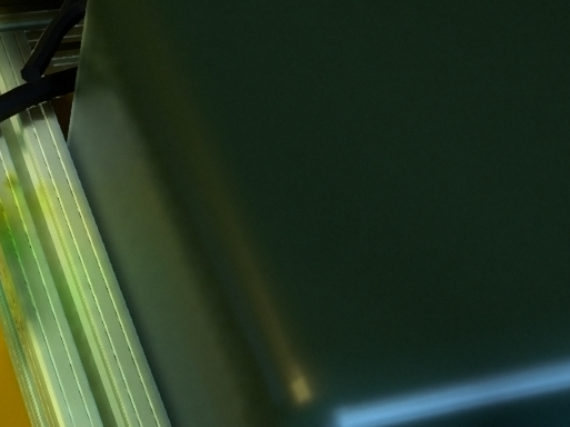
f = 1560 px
The camera sees pixel (519, 58) at a depth of 54.8 centimetres.
The distance from the camera to pixel (502, 395) is 46.2 centimetres.
The distance from the camera to pixel (117, 380) is 53.1 centimetres.
Straight-line distance, pixel (117, 380) to pixel (430, 159): 13.1 centimetres.
A string stretched from pixel (552, 222) to pixel (483, 151) would measure 3.4 centimetres.
